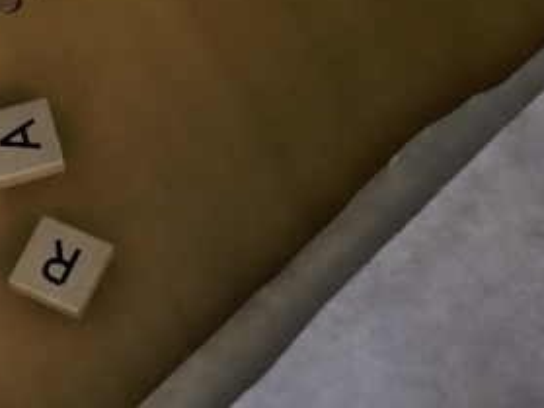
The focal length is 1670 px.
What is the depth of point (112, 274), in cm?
40.3
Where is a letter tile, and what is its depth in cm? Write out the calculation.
Location: (24, 157)
Edges: (9, 107), (29, 179)
Span in the image = sqrt((29 - 9)^2 + (179 - 107)^2) = 75 px
True span: about 1.9 cm
Depth = focal length * true span / span in the image = 1670 * 1.9 / 75 = 42.3 cm
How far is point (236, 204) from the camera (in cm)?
40.8
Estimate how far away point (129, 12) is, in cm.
43.7
